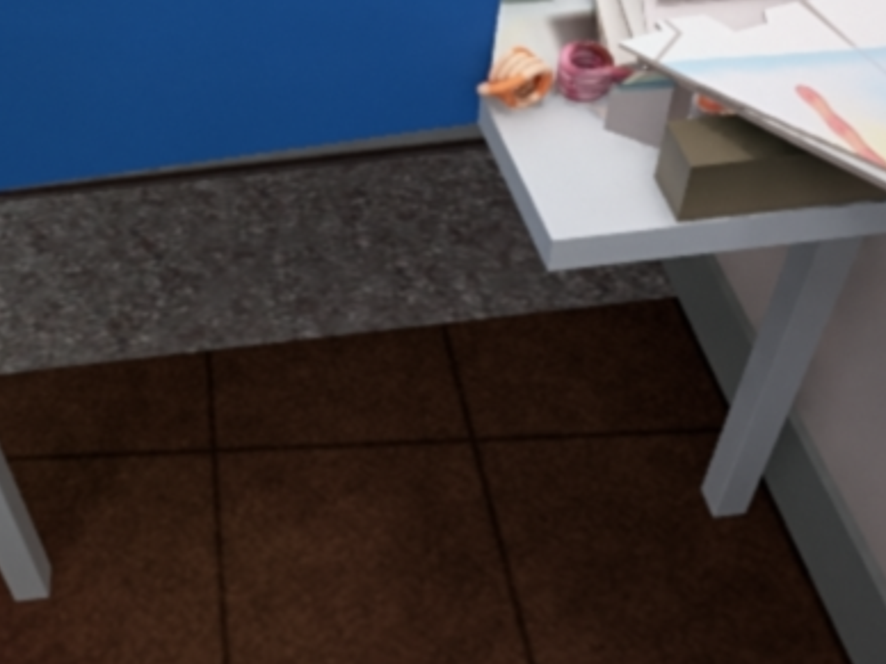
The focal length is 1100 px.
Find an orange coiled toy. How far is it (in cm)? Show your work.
Location: (524, 67)
Edges: (493, 64), (541, 98)
Size in pixels = √((541 − 493)² + (98 − 64)²) = 59 px
Physical size ≈ 3.8 cm
Distance from the camera = focal length × physical size ÷ size in pixels = 1100 × 3.8 ÷ 59 = 70.8 cm
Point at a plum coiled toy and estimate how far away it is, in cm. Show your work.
Location: (590, 76)
Edges: (569, 99), (607, 49)
Size in pixels = √((607 − 569)² + (99 − 49)²) = 63 px
Physical size ≈ 3.9 cm
Distance from the camera = focal length × physical size ÷ size in pixels = 1100 × 3.9 ÷ 63 = 68.1 cm
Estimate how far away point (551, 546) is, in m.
1.166
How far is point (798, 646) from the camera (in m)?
1.073
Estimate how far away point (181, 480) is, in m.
1.253
